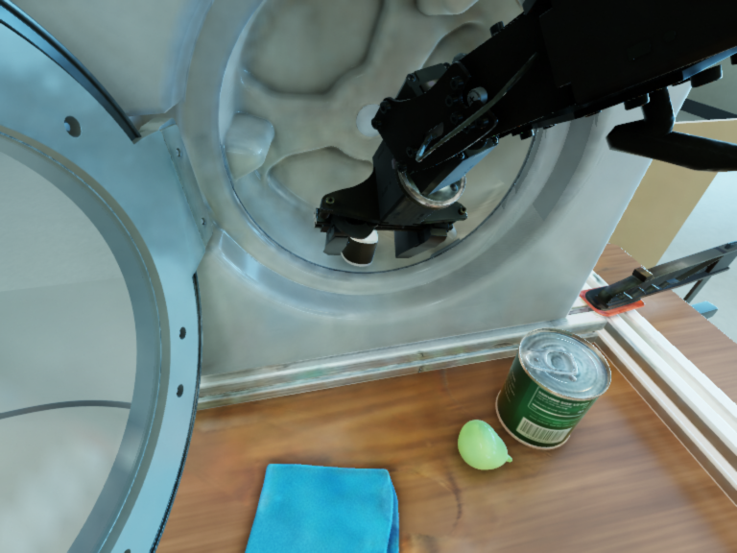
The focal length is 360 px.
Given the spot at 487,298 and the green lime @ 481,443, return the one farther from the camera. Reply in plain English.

The spot at 487,298.

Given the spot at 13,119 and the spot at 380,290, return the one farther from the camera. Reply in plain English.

The spot at 380,290.

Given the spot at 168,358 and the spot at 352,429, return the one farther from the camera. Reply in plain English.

The spot at 352,429.

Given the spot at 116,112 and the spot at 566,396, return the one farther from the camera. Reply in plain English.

The spot at 566,396.

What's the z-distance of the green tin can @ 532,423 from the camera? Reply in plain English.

Around 296 millimetres.

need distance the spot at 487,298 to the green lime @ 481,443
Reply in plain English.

Just about 122 millimetres.

